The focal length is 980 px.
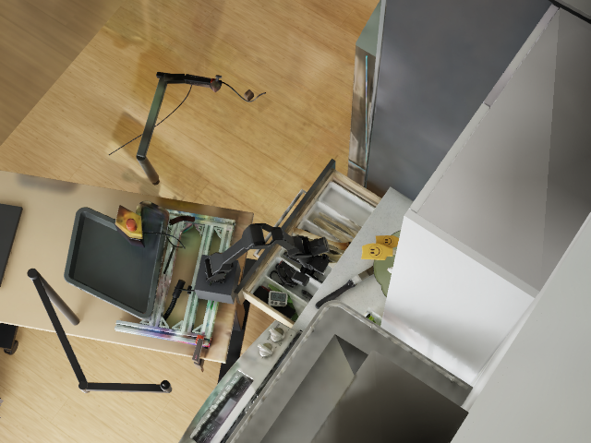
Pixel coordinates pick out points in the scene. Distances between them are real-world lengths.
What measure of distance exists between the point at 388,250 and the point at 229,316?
0.69m

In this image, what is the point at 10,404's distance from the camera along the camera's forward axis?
4.46m

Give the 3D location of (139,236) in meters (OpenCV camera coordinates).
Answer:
(-0.577, 0.056, 3.651)

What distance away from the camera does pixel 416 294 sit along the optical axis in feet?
8.22

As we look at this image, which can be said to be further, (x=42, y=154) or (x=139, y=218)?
(x=42, y=154)

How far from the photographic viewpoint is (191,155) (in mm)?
4856

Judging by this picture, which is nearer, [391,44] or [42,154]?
[391,44]

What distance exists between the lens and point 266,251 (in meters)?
3.77

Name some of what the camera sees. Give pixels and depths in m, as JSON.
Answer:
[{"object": "drawer", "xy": [356, 189], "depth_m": 3.917}, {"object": "white utensil tray", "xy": [337, 205], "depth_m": 3.947}]

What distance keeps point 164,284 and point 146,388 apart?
2.643ft

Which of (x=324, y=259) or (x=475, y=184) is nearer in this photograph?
(x=475, y=184)

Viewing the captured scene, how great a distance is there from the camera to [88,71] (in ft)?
16.52

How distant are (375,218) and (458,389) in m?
1.15

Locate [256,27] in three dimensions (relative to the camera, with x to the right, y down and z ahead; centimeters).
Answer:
(-20.3, -100.5, 509.4)

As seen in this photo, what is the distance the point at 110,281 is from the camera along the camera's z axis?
3.70 metres

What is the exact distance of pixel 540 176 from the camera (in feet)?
6.92

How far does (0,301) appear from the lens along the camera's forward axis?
3838mm

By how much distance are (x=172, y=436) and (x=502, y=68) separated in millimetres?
2494
